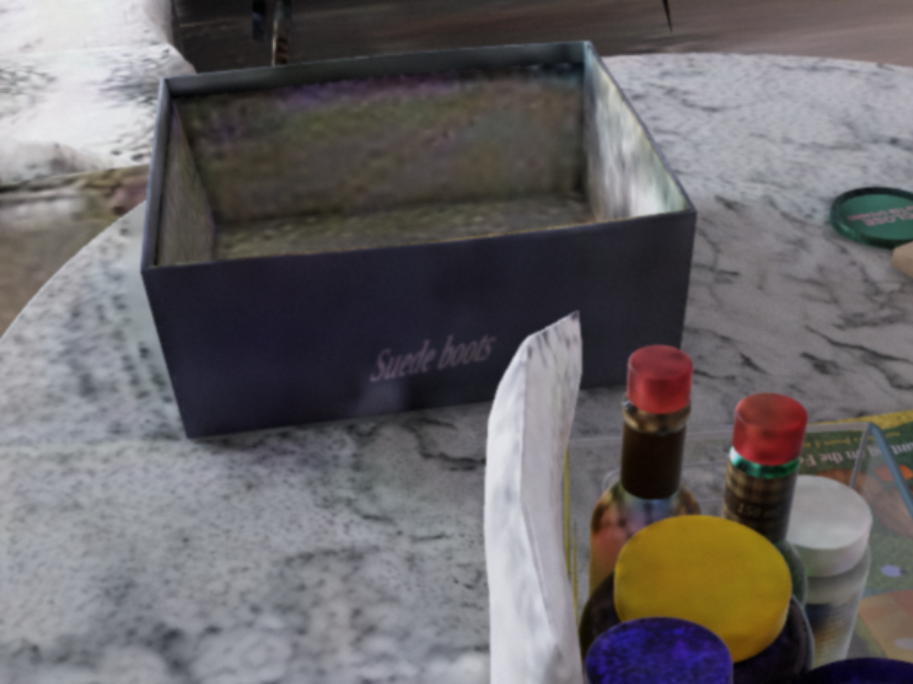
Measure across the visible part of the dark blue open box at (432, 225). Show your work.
Actual size ≈ 31.6 cm
Opposite edges: (141, 262), (686, 194)
Size in pixels = √((686 − 141)² + (262 − 194)²) = 549 px
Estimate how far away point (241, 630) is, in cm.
56.2
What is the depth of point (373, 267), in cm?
61.8
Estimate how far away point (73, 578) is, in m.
0.589
